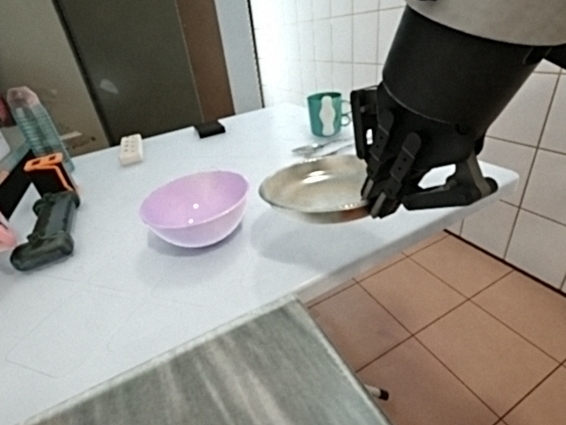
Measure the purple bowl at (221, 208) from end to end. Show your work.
Physical size: about 12.7 cm
Edge pixels: (149, 228), (248, 195)
Size in pixels = sqrt((248 - 149)^2 + (228 - 195)^2) = 104 px
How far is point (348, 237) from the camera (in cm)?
40.2
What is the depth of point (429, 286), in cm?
125.5
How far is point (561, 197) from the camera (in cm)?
105.2
